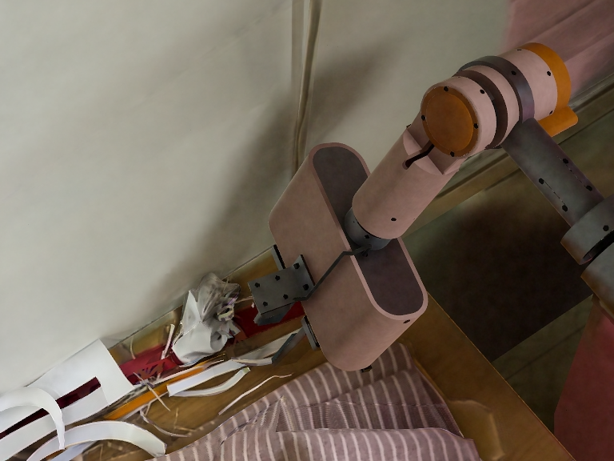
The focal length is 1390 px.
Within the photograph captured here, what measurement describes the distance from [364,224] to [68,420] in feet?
0.972

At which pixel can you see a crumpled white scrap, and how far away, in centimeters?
(218, 312), 112.4 centimeters

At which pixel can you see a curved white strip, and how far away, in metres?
(94, 428), 1.094 metres

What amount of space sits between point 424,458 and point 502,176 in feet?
1.378

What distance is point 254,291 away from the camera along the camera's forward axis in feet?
3.345

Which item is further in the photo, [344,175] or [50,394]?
[50,394]

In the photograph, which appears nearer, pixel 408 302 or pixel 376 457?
pixel 408 302

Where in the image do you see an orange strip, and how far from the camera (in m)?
(111, 415), 1.105 m

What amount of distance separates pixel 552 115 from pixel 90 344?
1.388 feet

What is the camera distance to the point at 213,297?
1141 millimetres

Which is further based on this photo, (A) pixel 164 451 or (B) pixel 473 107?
(A) pixel 164 451

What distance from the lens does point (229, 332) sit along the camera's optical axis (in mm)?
1146

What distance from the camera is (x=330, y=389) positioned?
3.681ft

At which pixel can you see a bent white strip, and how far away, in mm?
(233, 380), 1125 mm

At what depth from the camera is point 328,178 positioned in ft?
3.271

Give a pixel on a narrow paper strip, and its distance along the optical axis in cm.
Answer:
[186, 385], 111.7 cm

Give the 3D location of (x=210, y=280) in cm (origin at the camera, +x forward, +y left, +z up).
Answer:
(114.9, 7.9, -4.1)

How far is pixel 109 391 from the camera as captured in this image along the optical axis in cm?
108.8

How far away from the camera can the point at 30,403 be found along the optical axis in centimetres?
109.0

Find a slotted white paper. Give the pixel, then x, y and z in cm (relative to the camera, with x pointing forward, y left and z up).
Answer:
(75,370), at (110.7, 18.4, -11.2)

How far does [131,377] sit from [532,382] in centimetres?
94.0

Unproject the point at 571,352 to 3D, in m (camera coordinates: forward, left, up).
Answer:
(1.965, -0.373, -0.172)

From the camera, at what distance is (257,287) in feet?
3.345
